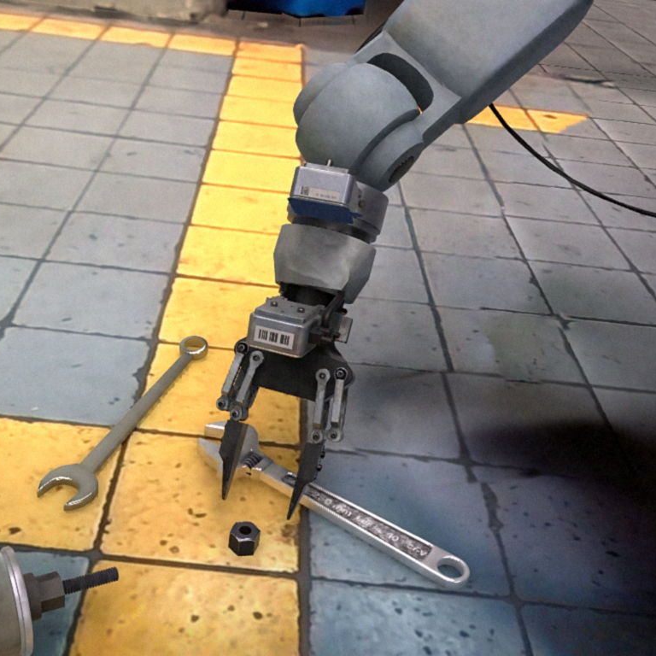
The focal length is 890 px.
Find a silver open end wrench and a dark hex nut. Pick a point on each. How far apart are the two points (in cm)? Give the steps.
Silver open end wrench: at (85, 489), depth ≈ 70.2 cm
Dark hex nut: at (243, 540), depth ≈ 66.1 cm
Offset in the image plane ≈ 12.8 cm
Depth offset = 70.2 - 66.1 = 4.1 cm
Straight-line distance = √(offset in the image plane² + depth offset²) = √(12.8² + 4.1²) = 13.4 cm
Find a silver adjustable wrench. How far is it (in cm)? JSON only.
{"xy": [320, 501], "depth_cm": 71.6}
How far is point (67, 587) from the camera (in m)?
0.571
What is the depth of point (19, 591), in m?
0.532
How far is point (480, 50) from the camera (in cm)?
67.2
